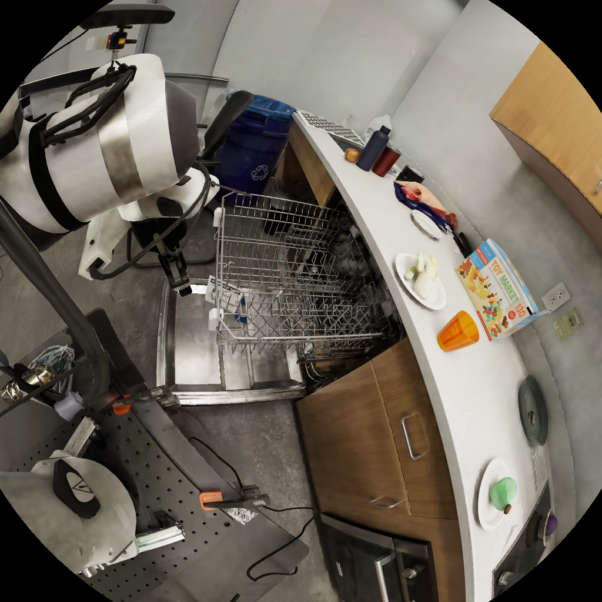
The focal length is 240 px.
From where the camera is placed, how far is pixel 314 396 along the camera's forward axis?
0.91 m

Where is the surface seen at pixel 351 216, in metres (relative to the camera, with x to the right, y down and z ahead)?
(0.178, -0.297, 0.807)

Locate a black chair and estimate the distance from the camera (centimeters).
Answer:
(237,100), 87.5 centimeters

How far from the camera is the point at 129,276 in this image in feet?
3.84

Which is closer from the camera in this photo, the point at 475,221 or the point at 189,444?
the point at 189,444

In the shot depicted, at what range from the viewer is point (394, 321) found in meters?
1.27

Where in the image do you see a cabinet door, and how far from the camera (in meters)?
(347, 405), 0.705 meters

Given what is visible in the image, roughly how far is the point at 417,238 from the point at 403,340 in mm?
396

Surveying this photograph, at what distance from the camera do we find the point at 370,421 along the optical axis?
0.60m

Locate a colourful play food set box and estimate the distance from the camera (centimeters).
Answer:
[494, 291], 58.4 centimeters

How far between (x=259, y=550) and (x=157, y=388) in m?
0.33

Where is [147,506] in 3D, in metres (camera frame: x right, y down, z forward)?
(-0.239, 0.321, 0.230)

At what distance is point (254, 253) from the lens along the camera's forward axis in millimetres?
1632

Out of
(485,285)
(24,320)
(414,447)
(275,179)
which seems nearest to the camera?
(414,447)

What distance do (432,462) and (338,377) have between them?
478 millimetres

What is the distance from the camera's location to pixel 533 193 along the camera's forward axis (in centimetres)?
58.5

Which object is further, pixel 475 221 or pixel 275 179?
pixel 275 179

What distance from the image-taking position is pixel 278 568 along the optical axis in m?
0.23

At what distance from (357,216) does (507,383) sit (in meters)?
0.69

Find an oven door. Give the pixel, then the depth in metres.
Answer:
[351,558], 0.521 metres

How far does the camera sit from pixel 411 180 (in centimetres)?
98.6
